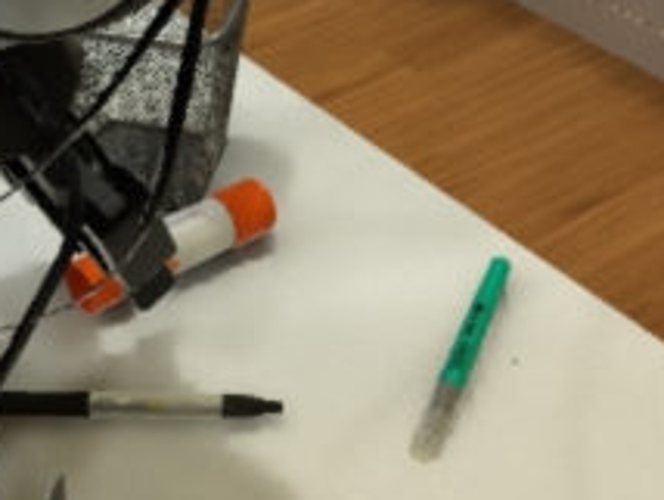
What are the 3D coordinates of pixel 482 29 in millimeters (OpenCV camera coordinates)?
(220, -325, 2354)

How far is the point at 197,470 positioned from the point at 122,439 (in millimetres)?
36

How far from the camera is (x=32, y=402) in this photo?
65.2 centimetres

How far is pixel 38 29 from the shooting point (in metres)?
0.424

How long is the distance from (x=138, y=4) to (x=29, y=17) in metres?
0.032

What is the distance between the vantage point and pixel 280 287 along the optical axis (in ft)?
2.405

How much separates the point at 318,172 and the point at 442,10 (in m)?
1.627

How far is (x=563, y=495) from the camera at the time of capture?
0.639 m

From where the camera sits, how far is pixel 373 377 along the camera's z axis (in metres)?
0.688

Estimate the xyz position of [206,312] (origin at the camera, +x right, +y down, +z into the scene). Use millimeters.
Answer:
(-57, 28, 717)

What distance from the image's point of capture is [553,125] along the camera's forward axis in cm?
215.9

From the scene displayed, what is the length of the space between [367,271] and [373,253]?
1.5 centimetres

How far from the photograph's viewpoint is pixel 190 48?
0.444m

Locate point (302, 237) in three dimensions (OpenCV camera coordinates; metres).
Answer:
(-0.014, -0.006, 0.764)

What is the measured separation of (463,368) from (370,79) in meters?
1.582

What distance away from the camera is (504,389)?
686 mm

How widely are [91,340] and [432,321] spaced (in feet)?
0.507

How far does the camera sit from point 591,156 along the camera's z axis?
2.105 m
